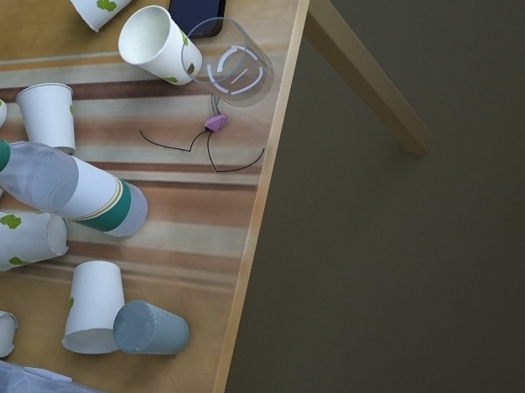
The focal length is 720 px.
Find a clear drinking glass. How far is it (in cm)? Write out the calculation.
Location: (245, 68)
Opposite edges: (192, 29), (262, 99)
Span in pixels = √((262 − 192)² + (99 − 29)²) = 99 px
Real span ≈ 10.7 cm
Depth = focal length × real span ÷ span in pixels = 720 × 10.7 ÷ 99 = 77.8 cm
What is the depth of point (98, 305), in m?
0.760
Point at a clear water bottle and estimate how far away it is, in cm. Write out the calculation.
Location: (97, 210)
Opposite edges: (60, 217), (85, 162)
Span in pixels = √((85 − 60)² + (217 − 162)²) = 60 px
Real span ≈ 6.3 cm
Depth = focal length × real span ÷ span in pixels = 720 × 6.3 ÷ 60 = 75.6 cm
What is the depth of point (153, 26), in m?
0.850
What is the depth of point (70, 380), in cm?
73.4
